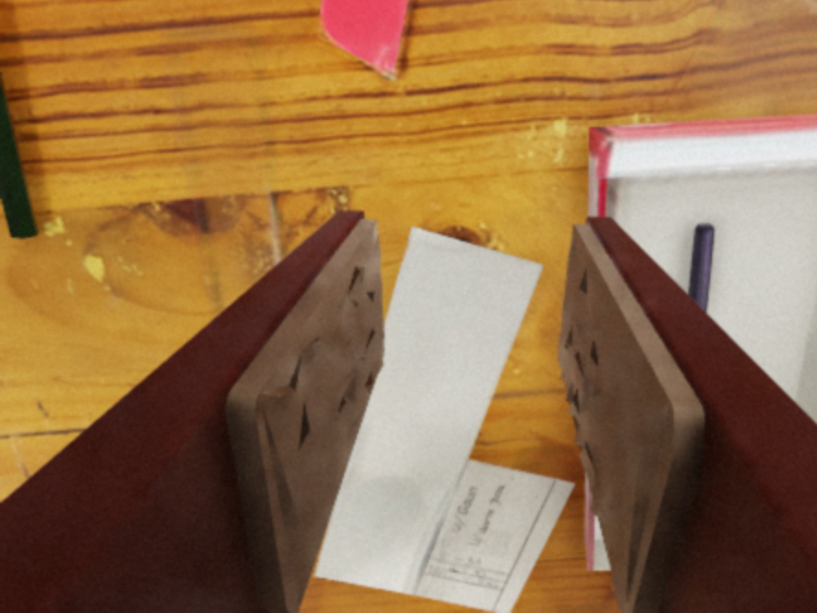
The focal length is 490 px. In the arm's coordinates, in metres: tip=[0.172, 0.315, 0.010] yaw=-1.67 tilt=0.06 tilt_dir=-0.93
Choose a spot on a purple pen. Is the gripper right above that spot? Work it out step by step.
Purple pen: pixel (703, 229)
Where the gripper would land: (465, 170)
Error right in the image ≈ 0.082 m
Error up in the image ≈ -0.018 m
Image right, in the arm's axes = (cos(yaw), sin(yaw)) = (cos(-1.67), sin(-1.67)) = (-0.099, -0.995)
Image up, in the arm's axes = (-sin(yaw), cos(yaw)) = (0.995, -0.099)
Move = error right × image right + error up × image up = 0.082 × (-0.099, -0.995) + (-0.018) × (0.995, -0.099) = (-0.026, -0.080) m
New position = tip + move = (0.172, 0.315) + (-0.026, -0.080) = (0.146, 0.235) m
Length of the move = √((-0.026)² + (-0.080)²) = 0.084 m
Lined up (within 0.02 m)? 0.084 ≥ 0.02, so no
